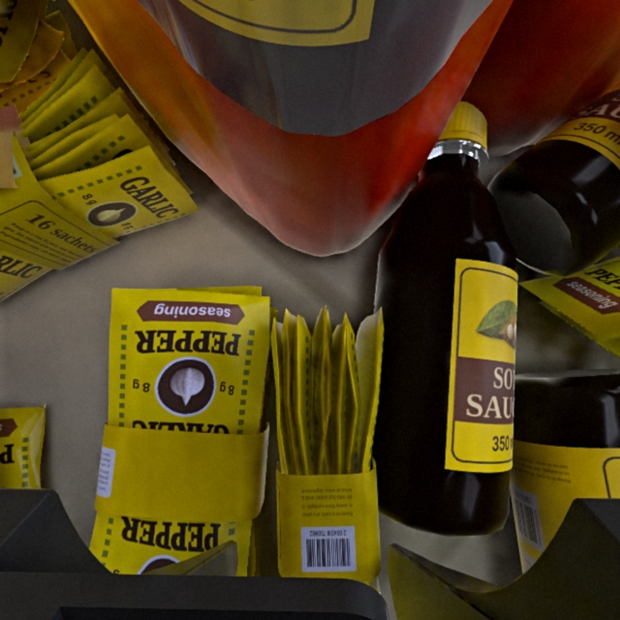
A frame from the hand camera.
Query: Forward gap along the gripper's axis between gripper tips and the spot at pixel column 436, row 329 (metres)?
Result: About 0.025 metres along the axis.
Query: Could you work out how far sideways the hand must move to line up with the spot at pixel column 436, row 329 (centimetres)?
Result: Close to 4.5 centimetres to the right.
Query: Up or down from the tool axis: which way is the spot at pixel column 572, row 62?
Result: Move up.
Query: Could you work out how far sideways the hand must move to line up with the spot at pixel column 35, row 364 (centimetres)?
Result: 14.5 centimetres to the left.
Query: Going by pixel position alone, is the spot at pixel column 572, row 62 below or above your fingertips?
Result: In the photo, the spot at pixel column 572, row 62 is above the fingertips.
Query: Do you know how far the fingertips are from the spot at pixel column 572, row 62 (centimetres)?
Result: Around 20.1 centimetres to the spot at pixel column 572, row 62.
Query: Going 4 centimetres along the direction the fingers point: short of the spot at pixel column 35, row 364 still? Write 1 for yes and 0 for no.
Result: 1
